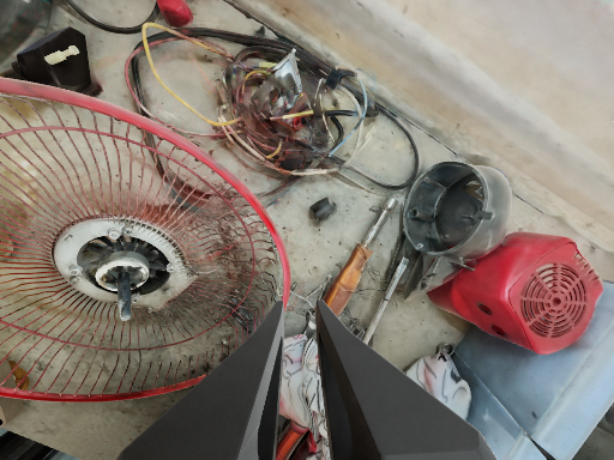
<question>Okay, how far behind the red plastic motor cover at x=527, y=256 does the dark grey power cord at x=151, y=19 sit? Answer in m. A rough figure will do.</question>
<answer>0.04 m</answer>
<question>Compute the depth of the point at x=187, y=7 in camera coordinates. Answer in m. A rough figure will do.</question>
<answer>0.23 m</answer>
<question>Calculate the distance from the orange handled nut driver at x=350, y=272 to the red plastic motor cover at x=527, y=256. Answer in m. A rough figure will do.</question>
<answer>0.15 m</answer>
